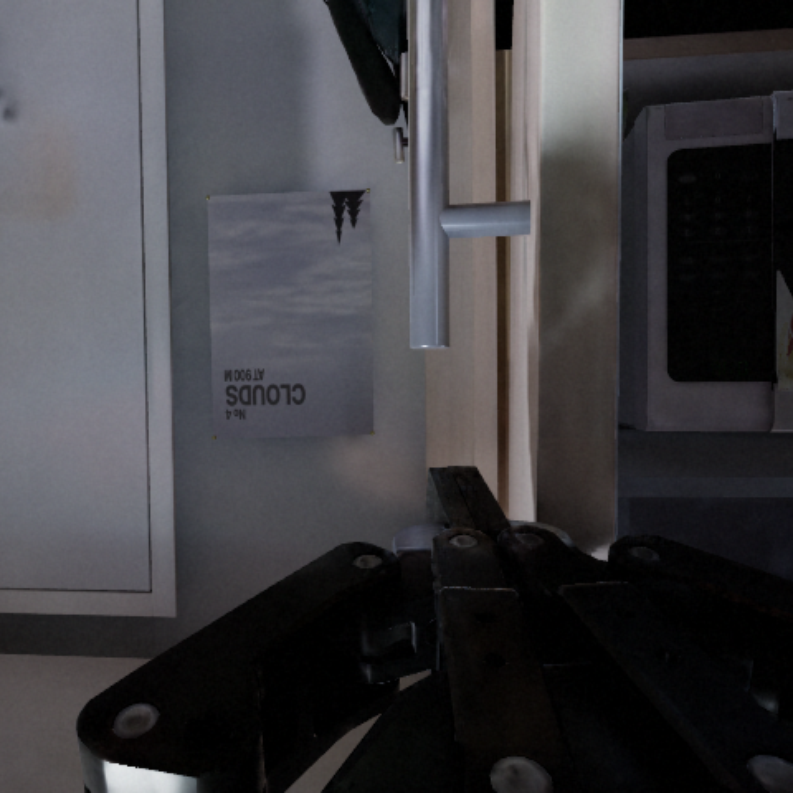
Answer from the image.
Prompt: Please tell me how far I should go up or down in the gripper's frame to center on the spot at [436, 56].
Options: up 11.4 cm | down 11.4 cm
Response: up 11.4 cm

Prompt: What translation, sideways and vertical only, points the jaws at the spot at [412, 311]?
Options: left 0.5 cm / down 4.3 cm | left 0.5 cm / up 4.3 cm
Response: left 0.5 cm / up 4.3 cm

Prompt: If the end effector travels 2 cm straight along where it's pointed, does it stop short of the spot at [412, 311]?
Options: Yes | No
Response: Yes

